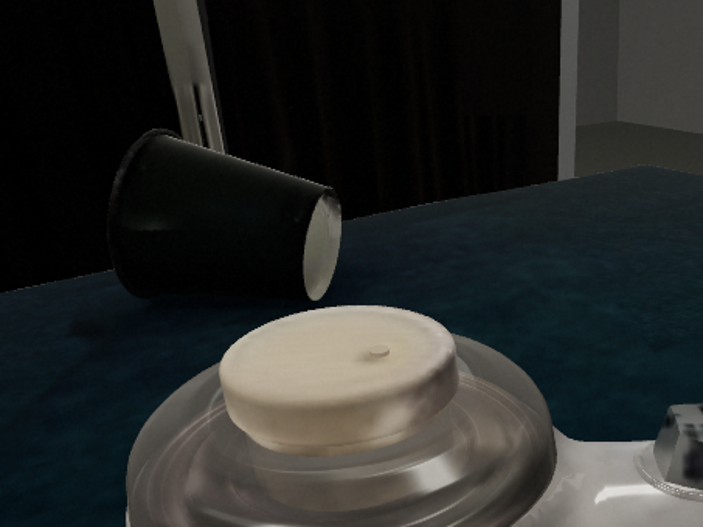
- Which would the camera see as farther away: the black cup at (176, 211) or the spot at pixel (455, 383)?
- the black cup at (176, 211)
- Could you figure out which of the spot at pixel (174, 196) and the spot at pixel (682, 436) is farther away?
- the spot at pixel (174, 196)
- Hey, which is nearer the camera, the spot at pixel (242, 259) or the spot at pixel (301, 360)?
- the spot at pixel (301, 360)
- Determine the distance from the black cup at (176, 211) to the spot at pixel (225, 213).
- 23 mm
- In the actual world, the spot at pixel (322, 285) is how far from the spot at pixel (682, 436)?
- 373 mm
- The spot at pixel (225, 213) — depth?
- 432 mm
- What's the depth of the spot at pixel (322, 285) in this frame?
- 473 mm
